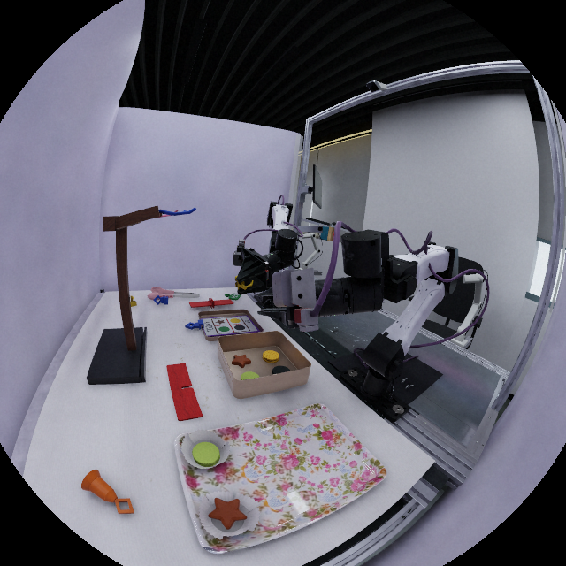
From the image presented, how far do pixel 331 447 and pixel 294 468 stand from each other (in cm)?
8.0

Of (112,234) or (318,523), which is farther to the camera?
(112,234)

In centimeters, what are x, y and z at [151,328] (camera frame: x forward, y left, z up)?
(63.1, 42.6, -14.8)

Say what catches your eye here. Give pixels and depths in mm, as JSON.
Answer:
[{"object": "brown tin lid", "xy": [229, 311], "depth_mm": 830}, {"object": "cookie tin box", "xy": [281, 346], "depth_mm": 631}, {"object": "divider", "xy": [177, 377], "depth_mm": 444}, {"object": "stand", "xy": [110, 352], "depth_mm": 436}, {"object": "green round cookie", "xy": [203, 454], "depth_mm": 261}, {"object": "white paper cup", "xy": [209, 506], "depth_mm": 177}]

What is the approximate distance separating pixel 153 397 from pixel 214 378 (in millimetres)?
153

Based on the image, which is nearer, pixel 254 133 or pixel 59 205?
pixel 59 205

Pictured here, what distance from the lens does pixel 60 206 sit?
0.368 m

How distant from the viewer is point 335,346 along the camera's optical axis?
27.01 inches

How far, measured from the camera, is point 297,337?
728mm

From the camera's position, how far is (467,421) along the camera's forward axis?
1.093 ft

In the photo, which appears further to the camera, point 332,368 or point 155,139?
point 155,139

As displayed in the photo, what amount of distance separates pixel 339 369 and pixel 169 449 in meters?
0.454

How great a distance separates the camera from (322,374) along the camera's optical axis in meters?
0.540

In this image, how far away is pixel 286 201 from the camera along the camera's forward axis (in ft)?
3.982

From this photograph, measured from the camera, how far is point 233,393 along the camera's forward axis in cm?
42.6

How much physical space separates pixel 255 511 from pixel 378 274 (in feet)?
1.200

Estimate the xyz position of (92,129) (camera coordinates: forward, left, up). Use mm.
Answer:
(389, 583, 469)

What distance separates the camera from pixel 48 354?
12.82 inches
